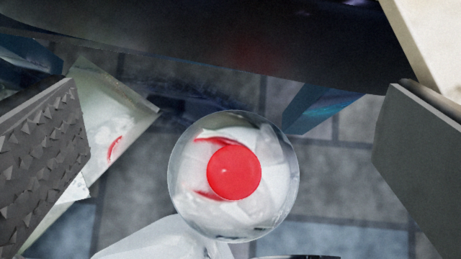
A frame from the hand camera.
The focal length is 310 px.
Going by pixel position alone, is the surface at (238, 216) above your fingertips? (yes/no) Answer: no
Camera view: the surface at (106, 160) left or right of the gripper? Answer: left
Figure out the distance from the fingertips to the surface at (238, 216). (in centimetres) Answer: approx. 18.5 cm
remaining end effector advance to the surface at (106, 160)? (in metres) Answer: approx. 0.275 m
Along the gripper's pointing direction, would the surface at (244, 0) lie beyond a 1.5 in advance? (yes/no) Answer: yes
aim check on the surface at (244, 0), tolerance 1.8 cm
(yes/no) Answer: no
